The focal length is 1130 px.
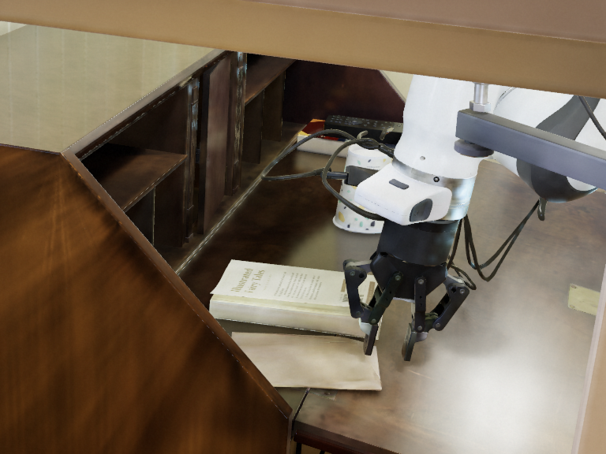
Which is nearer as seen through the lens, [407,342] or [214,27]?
[214,27]

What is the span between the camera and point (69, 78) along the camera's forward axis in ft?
4.239

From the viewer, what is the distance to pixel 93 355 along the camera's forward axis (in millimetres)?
1126

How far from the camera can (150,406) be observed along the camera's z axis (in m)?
1.132

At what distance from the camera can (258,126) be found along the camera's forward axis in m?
1.798

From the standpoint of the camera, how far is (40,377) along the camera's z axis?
1152mm

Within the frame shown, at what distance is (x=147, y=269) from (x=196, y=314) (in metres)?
0.063

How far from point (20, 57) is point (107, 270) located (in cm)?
39.8

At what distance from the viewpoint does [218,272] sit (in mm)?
1435

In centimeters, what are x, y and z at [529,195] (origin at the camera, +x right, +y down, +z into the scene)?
(37.3, -5.1, 185.6)

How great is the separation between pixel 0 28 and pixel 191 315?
622 mm

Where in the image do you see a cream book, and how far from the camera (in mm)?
(316, 293), 1342 mm

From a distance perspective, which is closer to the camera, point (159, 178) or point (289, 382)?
point (289, 382)

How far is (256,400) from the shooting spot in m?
1.099

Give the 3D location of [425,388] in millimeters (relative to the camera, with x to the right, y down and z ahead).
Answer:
(135, 177, 1234)

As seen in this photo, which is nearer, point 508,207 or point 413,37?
point 413,37

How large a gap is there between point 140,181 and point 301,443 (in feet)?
1.290

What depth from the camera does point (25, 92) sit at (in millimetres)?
1228
